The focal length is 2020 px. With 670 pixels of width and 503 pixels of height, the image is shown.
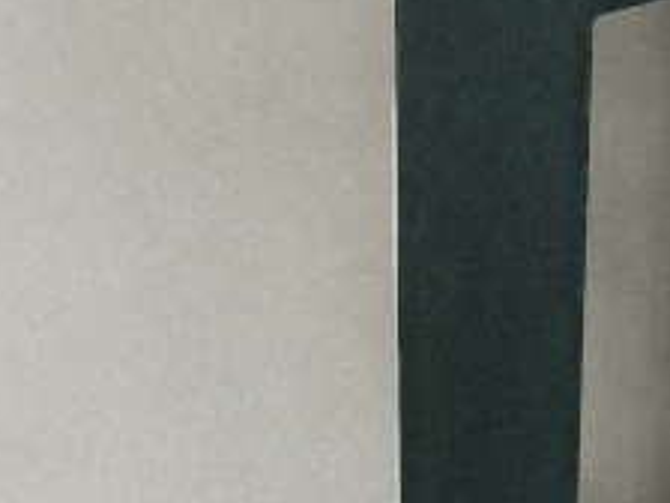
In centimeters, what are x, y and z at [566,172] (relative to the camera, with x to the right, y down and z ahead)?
(1.7, -0.6, 15.1)

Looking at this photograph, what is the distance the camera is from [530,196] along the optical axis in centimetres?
15.2

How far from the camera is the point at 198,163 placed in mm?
238

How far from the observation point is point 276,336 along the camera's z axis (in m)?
0.25

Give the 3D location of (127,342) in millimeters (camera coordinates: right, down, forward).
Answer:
(-25, 11, 248)

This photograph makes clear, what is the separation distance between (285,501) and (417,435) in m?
0.10

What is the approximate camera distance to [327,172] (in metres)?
0.24

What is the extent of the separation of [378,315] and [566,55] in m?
0.10

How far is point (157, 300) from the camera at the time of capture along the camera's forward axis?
9.66 inches

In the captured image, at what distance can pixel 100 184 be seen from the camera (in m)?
0.24

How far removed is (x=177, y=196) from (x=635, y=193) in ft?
0.18

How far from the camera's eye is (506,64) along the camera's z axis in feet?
0.49

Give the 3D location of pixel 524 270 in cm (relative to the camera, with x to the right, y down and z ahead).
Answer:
(1.5, 0.1, 15.5)

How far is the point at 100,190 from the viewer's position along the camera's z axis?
240 mm

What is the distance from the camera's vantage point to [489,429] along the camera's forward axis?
0.526 feet
